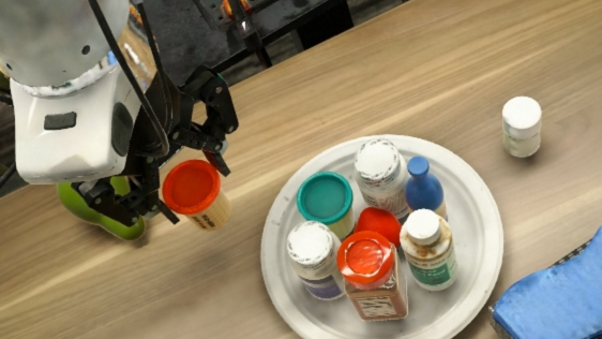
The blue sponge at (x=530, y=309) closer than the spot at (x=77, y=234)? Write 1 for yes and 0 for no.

1

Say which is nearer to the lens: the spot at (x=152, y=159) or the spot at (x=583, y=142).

The spot at (x=152, y=159) is in front.

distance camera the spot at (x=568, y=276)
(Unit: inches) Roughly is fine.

Looks like 23 inches.

